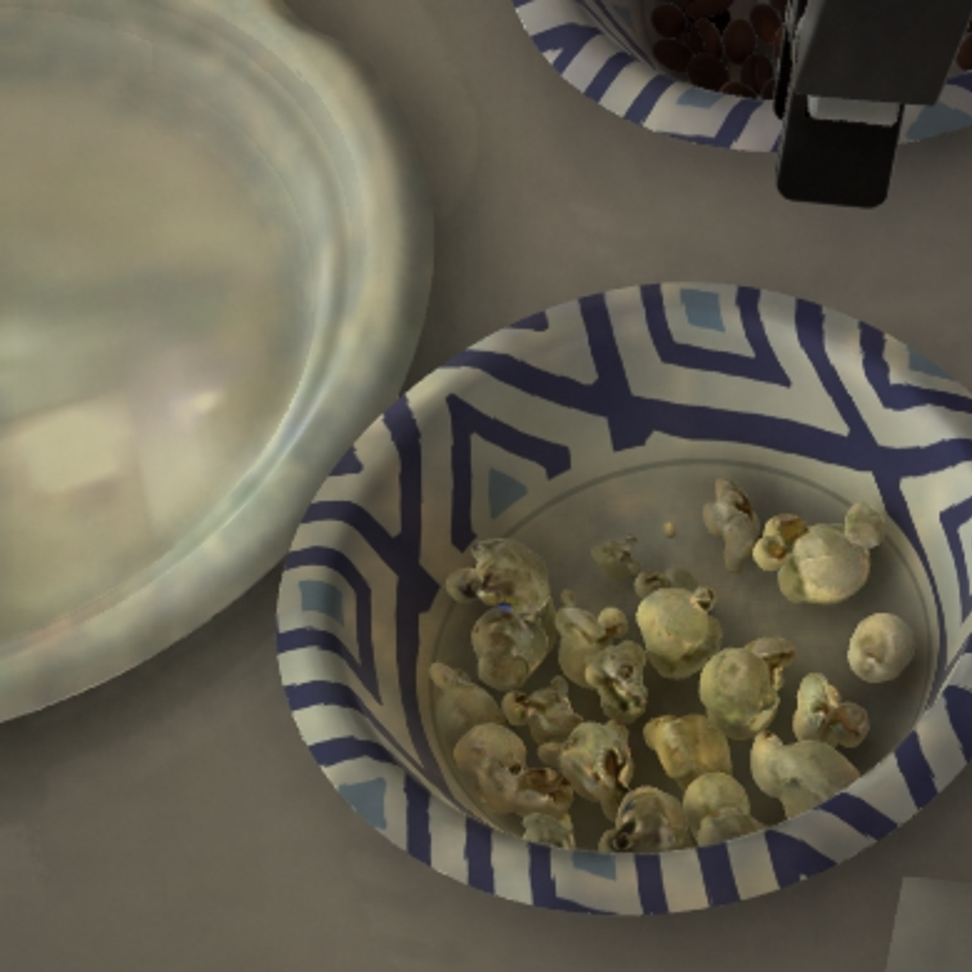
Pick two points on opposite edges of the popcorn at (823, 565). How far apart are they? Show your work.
True size ≈ 1.6 cm
Edges: (817, 525), (829, 602)
Size in the image = √((829 - 817)² + (602 - 525)²) = 78 px
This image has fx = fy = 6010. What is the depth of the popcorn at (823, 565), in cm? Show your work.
Depth = focal length · true size / size in the image = 6010 · 1.6 / 78 = 123.3 cm
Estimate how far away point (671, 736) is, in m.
1.16
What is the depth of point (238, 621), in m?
1.21
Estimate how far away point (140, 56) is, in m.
1.30
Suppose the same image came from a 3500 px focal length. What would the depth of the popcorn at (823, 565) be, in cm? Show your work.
Depth = focal length · true size / size in the image = 3500 · 1.6 / 78 = 71.8 cm
